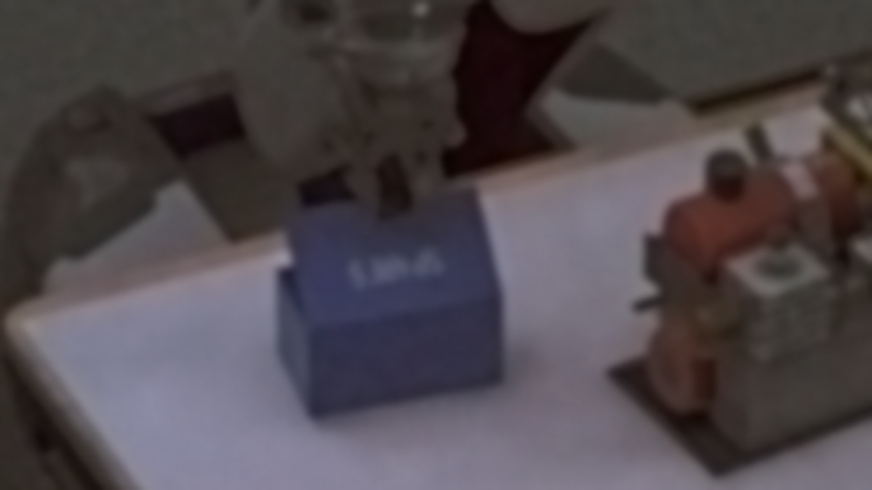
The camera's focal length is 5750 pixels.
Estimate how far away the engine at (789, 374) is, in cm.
410.7
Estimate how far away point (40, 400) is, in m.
4.679
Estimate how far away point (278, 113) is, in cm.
459.5
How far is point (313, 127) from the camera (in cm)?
454.1
